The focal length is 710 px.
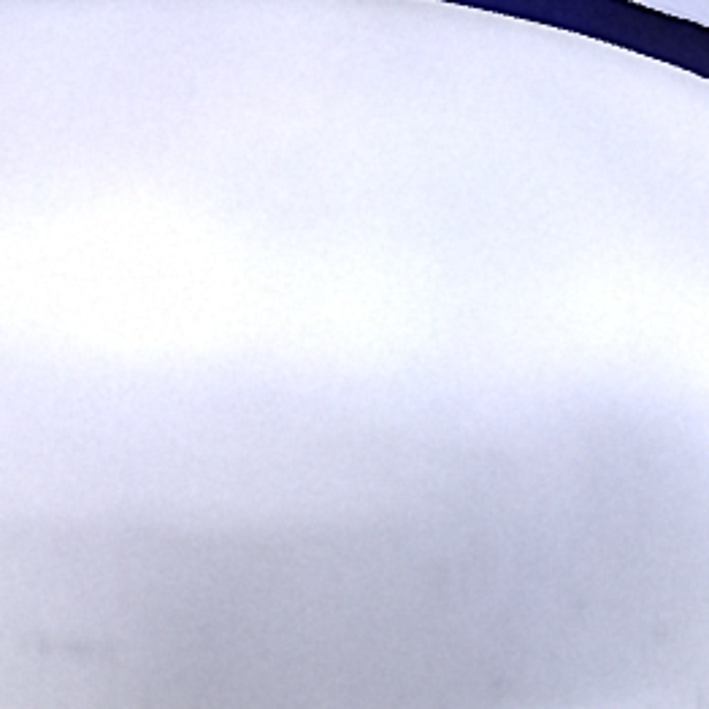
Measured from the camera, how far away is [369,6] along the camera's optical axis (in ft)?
1.02

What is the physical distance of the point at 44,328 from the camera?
0.22m

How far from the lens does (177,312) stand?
0.23m

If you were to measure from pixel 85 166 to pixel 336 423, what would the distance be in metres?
0.14

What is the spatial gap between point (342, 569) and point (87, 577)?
3.09 inches

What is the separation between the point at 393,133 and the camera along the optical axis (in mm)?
282

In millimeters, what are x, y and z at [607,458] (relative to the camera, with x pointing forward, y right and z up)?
(247, 93, -38)

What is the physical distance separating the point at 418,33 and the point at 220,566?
0.25 metres

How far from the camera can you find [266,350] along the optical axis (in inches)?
9.24

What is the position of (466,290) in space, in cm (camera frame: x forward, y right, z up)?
(26.0, 4.2, 2.4)

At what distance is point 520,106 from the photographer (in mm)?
305

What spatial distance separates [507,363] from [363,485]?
7.1cm

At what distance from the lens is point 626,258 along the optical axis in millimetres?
285

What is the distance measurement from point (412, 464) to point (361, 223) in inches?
3.63

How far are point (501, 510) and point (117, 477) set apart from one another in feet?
0.41

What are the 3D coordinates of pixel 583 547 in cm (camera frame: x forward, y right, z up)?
(23.2, 8.0, -6.7)

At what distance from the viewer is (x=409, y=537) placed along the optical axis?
0.22 m

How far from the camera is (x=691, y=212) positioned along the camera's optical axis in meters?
0.31
